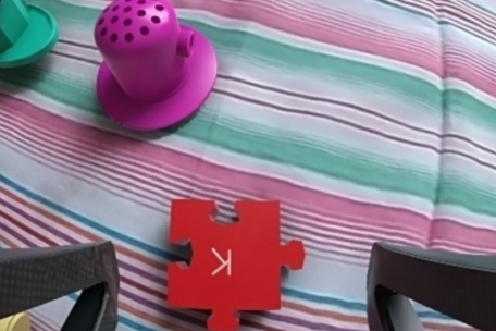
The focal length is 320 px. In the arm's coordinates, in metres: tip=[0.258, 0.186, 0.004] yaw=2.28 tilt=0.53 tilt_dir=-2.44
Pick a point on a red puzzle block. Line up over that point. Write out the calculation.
Red puzzle block: at (243, 264)
Spot straight below the gripper: (240, 269)
Gap right in the image ≈ 0.000 m
Gap up in the image ≈ 0.001 m
Image right, in the arm's axes = (cos(yaw), sin(yaw)) = (cos(2.28), sin(2.28)) = (-0.651, 0.759)
Image up, in the arm's axes = (-sin(yaw), cos(yaw)) = (-0.759, -0.651)
Move = gap right · image right + gap up · image up = 0.000 · (-0.651, 0.759) + 0.001 · (-0.759, -0.651) = (-0.001, -0.001) m
New position = tip + move = (0.258, 0.186) + (-0.001, -0.001) = (0.257, 0.185) m
Length of the move = √((-0.001)² + (-0.001)²) = 0.001 m
Lined up already (within 0.02 m)? 0.001 < 0.02, so yes
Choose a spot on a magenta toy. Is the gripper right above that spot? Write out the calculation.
Magenta toy: at (159, 80)
Spot straight below the gripper: (240, 269)
Gap right in the image ≈ -0.032 m
Gap up in the image ≈ 0.067 m
Image right, in the arm's axes = (cos(yaw), sin(yaw)) = (cos(2.28), sin(2.28)) = (-0.651, 0.759)
Image up, in the arm's axes = (-sin(yaw), cos(yaw)) = (-0.759, -0.651)
Move = gap right · image right + gap up · image up = -0.032 · (-0.651, 0.759) + 0.067 · (-0.759, -0.651) = (-0.030, -0.068) m
New position = tip + move = (0.258, 0.186) + (-0.030, -0.068) = (0.228, 0.118) m
Length of the move = √((-0.030)² + (-0.068)²) = 0.074 m
Lined up (within 0.02 m)? 0.074 ≥ 0.02, so no
